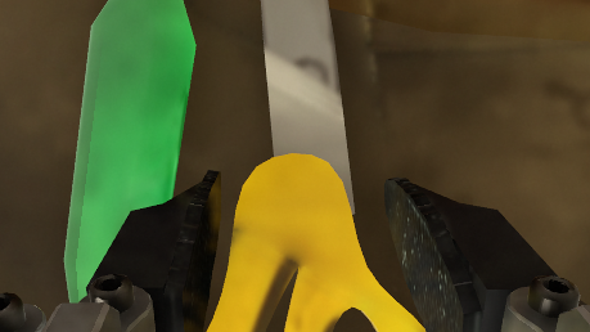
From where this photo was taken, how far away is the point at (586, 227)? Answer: About 137 millimetres.
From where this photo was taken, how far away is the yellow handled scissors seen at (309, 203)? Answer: About 128 millimetres.
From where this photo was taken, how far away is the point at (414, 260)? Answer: About 104 millimetres.
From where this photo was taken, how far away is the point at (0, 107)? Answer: About 136 millimetres.
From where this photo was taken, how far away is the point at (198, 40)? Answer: About 140 millimetres.
